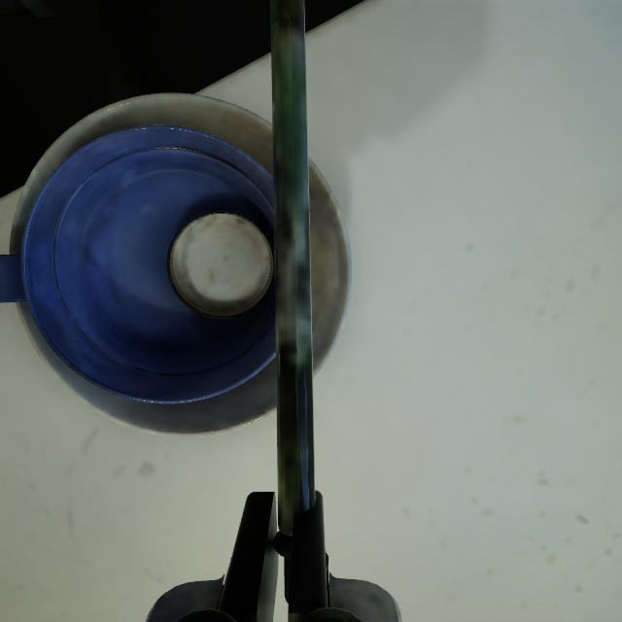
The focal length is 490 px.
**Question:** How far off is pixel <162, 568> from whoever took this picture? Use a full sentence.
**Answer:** Along the camera's viewing axis, pixel <162, 568> is 268 millimeters out.

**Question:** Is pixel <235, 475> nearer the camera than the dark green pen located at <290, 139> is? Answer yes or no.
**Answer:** No

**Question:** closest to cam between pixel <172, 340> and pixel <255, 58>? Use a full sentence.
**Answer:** Comparing how far pixel <172, 340> and pixel <255, 58> are from the camera, the nearer is pixel <172, 340>.

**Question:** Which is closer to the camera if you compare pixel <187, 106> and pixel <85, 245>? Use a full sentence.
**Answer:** Weighing pixel <187, 106> against pixel <85, 245> for camera distance, the nearer is pixel <187, 106>.

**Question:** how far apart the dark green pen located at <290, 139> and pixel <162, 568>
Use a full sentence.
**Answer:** The distance separating the dark green pen located at <290, 139> and pixel <162, 568> is roughly 251 millimeters.

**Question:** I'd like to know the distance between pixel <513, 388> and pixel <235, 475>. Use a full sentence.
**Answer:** The straight-line distance between pixel <513, 388> and pixel <235, 475> is 157 millimeters.

